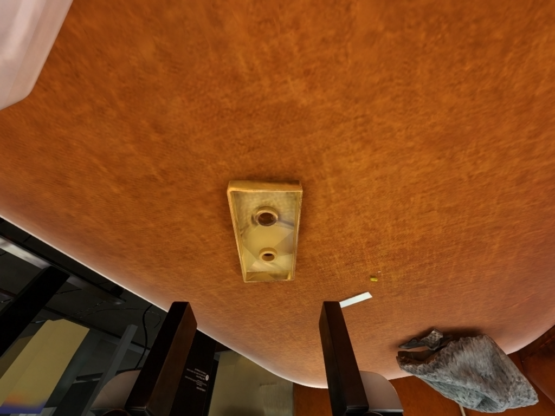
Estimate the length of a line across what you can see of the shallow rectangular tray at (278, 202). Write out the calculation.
True size ≈ 3.9 cm
Edges: (234, 231), (298, 230)
Size in the image = √((298 − 234)² + (231 − 230)²) = 64 px
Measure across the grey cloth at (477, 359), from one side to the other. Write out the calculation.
True size ≈ 9.4 cm
Edges: (452, 400), (491, 337)
Size in the image = √((491 − 452)² + (400 − 337)²) = 74 px
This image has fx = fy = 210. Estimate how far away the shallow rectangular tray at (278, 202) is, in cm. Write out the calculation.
Depth = focal length × true size / size in the image = 210 × 3.9 / 64 = 12.8 cm
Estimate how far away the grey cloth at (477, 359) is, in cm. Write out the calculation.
Depth = focal length × true size / size in the image = 210 × 9.4 / 74 = 26.7 cm
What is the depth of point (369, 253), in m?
0.166
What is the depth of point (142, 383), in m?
0.069
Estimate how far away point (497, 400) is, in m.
0.234
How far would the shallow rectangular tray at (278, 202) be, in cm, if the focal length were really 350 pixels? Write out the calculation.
Depth = focal length × true size / size in the image = 350 × 3.9 / 64 = 21.3 cm
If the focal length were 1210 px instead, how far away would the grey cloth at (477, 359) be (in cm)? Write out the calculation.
Depth = focal length × true size / size in the image = 1210 × 9.4 / 74 = 153.7 cm
